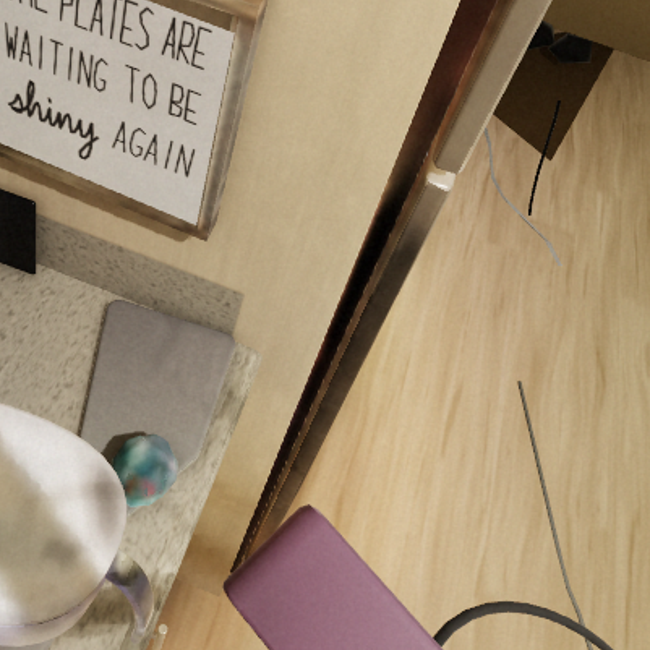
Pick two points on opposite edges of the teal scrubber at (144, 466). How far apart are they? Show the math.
Physical span ≈ 6.9 cm
Edge pixels: (133, 437), (158, 499)
Apparent span = √((158 - 133)² + (499 - 437)²) = 67 px
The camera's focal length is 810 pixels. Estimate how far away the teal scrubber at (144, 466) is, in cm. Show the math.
Distance = focal length × physical span / apparent span = 810 × 6.9 / 67 = 83.4 cm
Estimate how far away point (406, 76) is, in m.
0.685
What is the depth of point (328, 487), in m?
1.850
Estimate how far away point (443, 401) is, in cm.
206.6
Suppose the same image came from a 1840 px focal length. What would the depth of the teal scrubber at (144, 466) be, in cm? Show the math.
Distance = focal length × physical span / apparent span = 1840 × 6.9 / 67 = 189.5 cm
